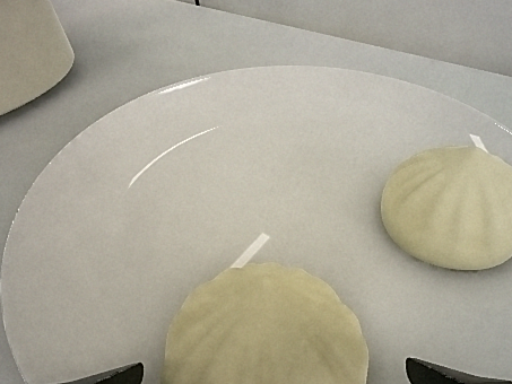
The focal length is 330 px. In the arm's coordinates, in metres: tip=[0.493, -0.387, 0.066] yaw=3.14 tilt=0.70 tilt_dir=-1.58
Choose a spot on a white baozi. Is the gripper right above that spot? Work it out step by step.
White baozi: at (452, 195)
Spot straight below the gripper: (276, 380)
Offset right in the image ~ 0.086 m
Offset up in the image ~ 0.074 m
Image right, in the arm's axes = (cos(yaw), sin(yaw)) = (cos(3.14), sin(3.14)) = (-1.000, 0.002)
Image up, in the arm's axes = (-sin(yaw), cos(yaw)) = (-0.002, -1.000)
Move = offset right * image right + offset up * image up = 0.086 * (-1.000, 0.002) + 0.074 * (-0.002, -1.000) = (-0.086, -0.074) m
New position = tip + move = (0.493, -0.387) + (-0.086, -0.074) = (0.407, -0.461) m
Length of the move = sqrt((-0.086)**2 + (-0.074)**2) = 0.113 m
Lined up (within 0.02 m)? 0.113 >= 0.02, so no
